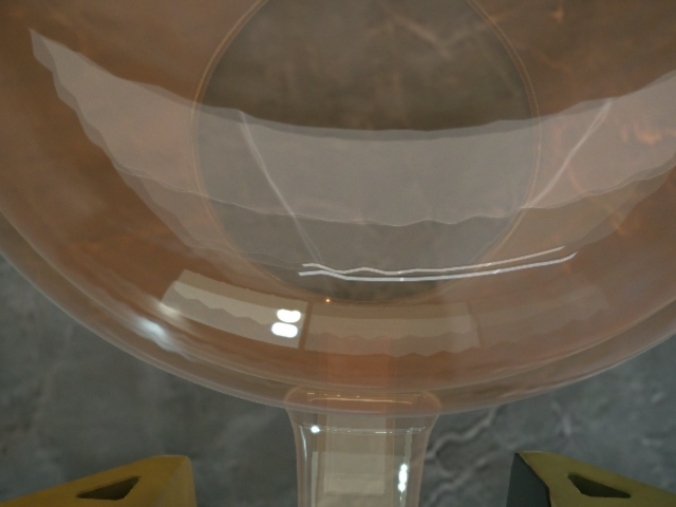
The range from the camera to the spot at (567, 493) is 75 millimeters.
The estimated depth of the spot at (102, 373) from the camera is 131 millimeters.
From where the picture was taken, the spot at (75, 506) is about 73 millimeters away.
The vector from the spot at (205, 407) to the spot at (567, 493) has a length of 75 millimeters.
